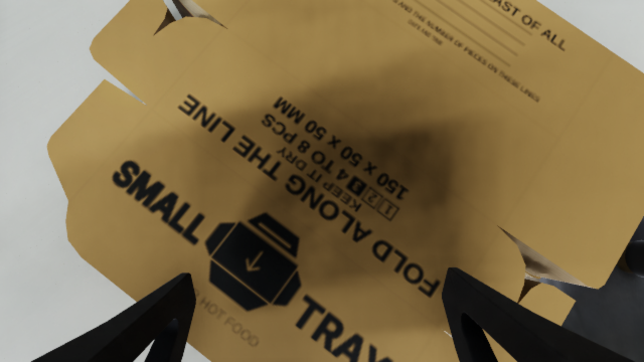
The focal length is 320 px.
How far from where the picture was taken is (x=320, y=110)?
0.146 m

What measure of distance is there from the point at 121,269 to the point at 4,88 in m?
0.166

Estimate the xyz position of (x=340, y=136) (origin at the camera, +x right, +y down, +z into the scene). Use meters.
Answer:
(0.008, -0.020, 0.145)

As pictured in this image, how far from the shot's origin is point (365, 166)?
144 millimetres

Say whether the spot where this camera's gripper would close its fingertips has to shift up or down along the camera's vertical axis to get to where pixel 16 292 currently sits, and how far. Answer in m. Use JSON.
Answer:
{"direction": "down", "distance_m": 0.028}

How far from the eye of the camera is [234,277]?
13.4 centimetres

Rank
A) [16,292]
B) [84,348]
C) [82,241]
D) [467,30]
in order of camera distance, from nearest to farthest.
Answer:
[84,348]
[82,241]
[467,30]
[16,292]

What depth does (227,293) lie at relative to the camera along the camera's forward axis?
0.438 ft

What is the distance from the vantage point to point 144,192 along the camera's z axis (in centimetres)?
13.8

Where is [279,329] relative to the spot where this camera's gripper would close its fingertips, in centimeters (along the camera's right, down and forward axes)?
(-1.6, 2.4, 1.8)

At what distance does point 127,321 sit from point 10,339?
0.175 m

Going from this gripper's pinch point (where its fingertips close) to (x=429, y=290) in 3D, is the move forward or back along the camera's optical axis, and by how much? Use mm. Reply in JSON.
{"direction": "forward", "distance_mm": 23}

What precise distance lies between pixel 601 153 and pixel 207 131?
17.9 cm

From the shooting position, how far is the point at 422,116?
14.8 cm

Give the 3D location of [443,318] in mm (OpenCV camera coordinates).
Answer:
(51, 58, 136)

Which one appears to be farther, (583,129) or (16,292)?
(16,292)

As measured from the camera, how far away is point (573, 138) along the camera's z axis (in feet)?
0.491

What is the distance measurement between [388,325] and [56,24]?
10.57 inches

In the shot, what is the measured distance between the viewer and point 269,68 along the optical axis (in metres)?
0.148

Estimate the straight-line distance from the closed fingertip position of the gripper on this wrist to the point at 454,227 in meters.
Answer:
0.067

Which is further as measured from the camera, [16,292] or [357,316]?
[16,292]

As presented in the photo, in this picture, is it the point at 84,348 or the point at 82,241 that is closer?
the point at 84,348

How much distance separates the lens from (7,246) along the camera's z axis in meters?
0.190

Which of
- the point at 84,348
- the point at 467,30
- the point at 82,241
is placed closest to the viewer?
the point at 84,348

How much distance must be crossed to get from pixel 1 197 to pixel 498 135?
10.95 inches

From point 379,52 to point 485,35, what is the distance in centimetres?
5.2

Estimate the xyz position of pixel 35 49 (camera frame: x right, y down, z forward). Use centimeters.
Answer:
(-18.4, -8.4, 20.8)
